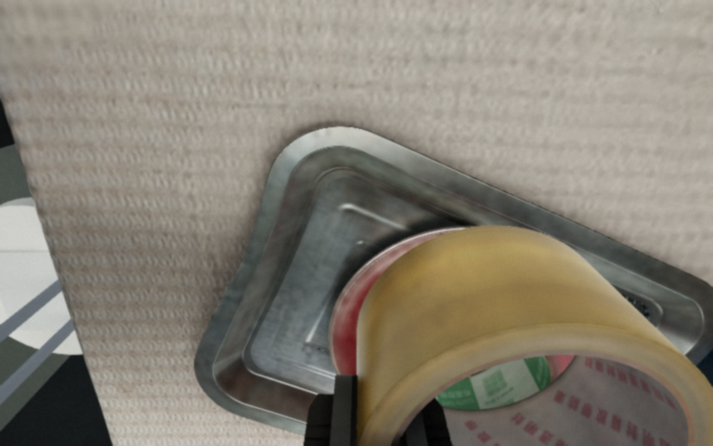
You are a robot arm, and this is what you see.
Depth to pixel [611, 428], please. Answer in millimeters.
Approx. 132 mm.

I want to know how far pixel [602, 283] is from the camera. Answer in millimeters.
Approx. 112 mm.

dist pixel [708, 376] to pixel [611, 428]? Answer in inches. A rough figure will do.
Approx. 6 in.

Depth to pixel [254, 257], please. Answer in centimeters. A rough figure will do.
Approx. 20 cm.

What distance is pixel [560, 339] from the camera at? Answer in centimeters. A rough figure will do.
Approx. 9 cm.

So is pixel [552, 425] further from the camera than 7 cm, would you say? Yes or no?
Yes.

